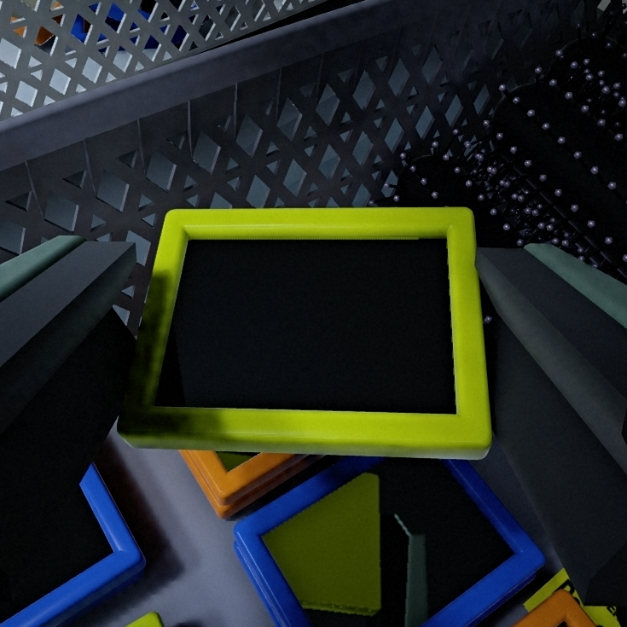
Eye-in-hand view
Which object has the greater depth, the grey basket seen at (256, 78) or the surface at (384, 453)?
A. the grey basket seen at (256, 78)
B. the surface at (384, 453)
Answer: A.
The surface at (431, 33) is how far from the camera?
A. 689 millimetres
B. 169 millimetres
C. 83 millimetres
D. 341 millimetres
Answer: B.
Estimate the extra distance from the camera to the surface at (315, 148) compared with the small yellow mirror seen at (356, 361).
A. 22 millimetres
B. 41 millimetres
C. 12 millimetres
D. 77 millimetres
Answer: D.
Depth of the surface at (98, 520) from the viewer?
A. 75 millimetres
B. 130 millimetres
C. 43 millimetres
D. 227 millimetres
Answer: B.
Please determine how far apart the grey basket seen at (256, 78) and the surface at (29, 420) are.
A. 103 millimetres
B. 63 millimetres
Answer: A.
